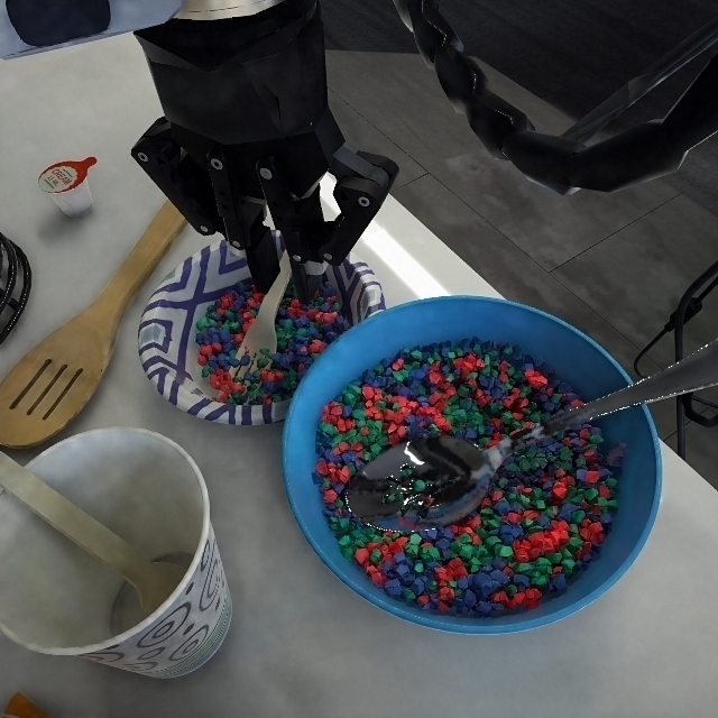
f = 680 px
viewer distance to the purple patterned paper bowl at column 158, row 331 - 41.6 cm
camera-to-metal spoon at column 472, row 477 distance - 34.7 cm
the beige utensil at column 256, row 337 observed depth - 43.4 cm
